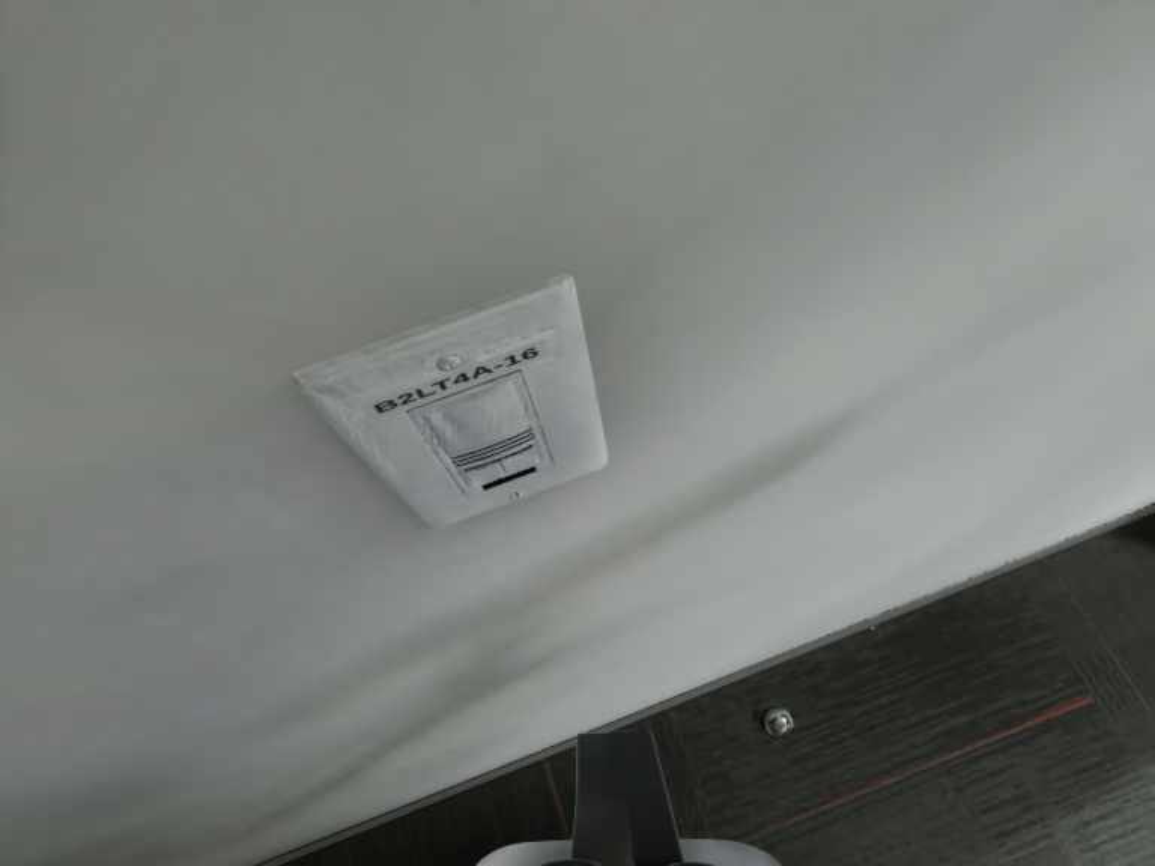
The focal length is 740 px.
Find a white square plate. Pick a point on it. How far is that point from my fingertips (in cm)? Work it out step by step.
Where the fingertips would meet: at (613, 796), depth: about 11.6 cm
White square plate: at (387, 396), depth: about 19.9 cm
Ahead = object depth - fingertip depth = 19.9 - 11.6 = 8.3 cm
Right of the fingertips: about -5.7 cm
Down from the fingertips: about -6.7 cm
Straight-line distance = sqrt(ahead^2 + right^2 + down^2) = sqrt(8.3^2 + (-5.7)^2 + (-6.7)^2) = 12.1 cm
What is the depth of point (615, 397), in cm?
25.7
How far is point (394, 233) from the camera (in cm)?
16.0
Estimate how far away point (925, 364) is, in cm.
33.1
